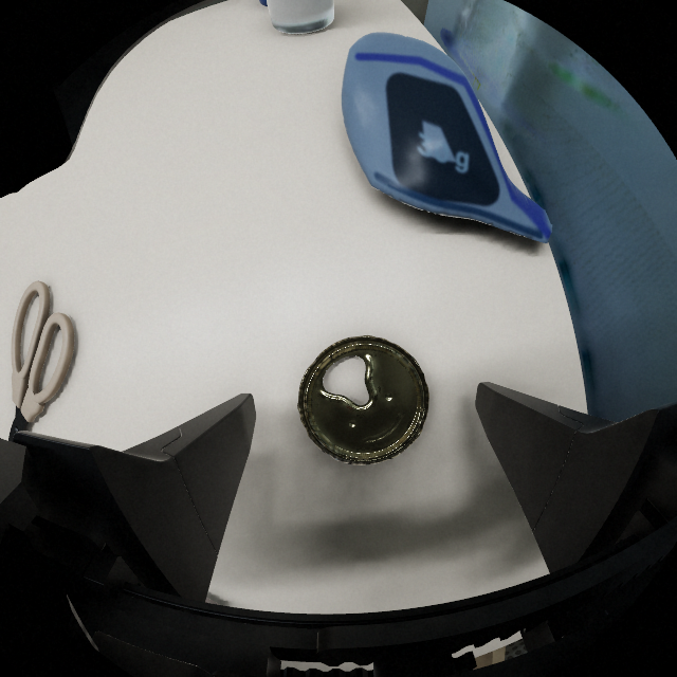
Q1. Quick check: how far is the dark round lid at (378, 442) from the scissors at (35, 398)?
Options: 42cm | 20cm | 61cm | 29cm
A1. 20cm

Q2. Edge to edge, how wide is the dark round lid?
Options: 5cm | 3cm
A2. 5cm

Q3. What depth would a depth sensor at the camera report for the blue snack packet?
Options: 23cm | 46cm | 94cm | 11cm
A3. 11cm

